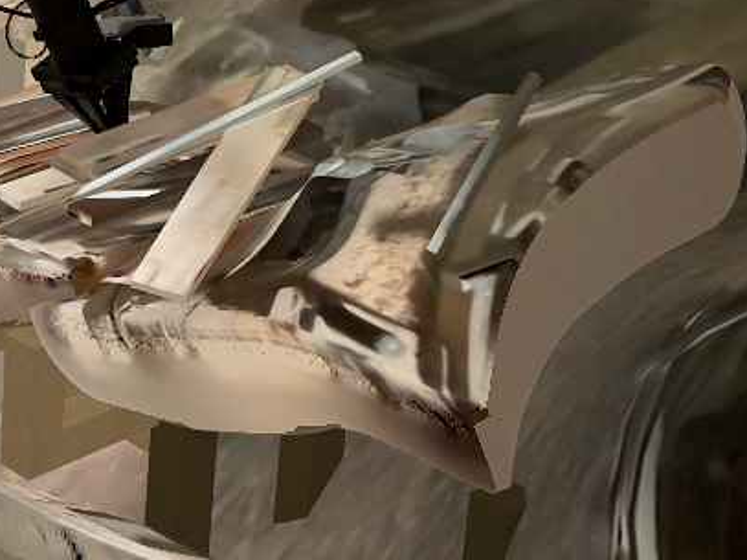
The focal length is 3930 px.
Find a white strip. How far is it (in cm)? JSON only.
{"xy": [90, 190], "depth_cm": 384.5}
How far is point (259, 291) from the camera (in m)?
3.69
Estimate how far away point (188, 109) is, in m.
3.99
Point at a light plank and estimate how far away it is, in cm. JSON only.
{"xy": [195, 243], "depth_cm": 377.3}
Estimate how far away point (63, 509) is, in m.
3.79
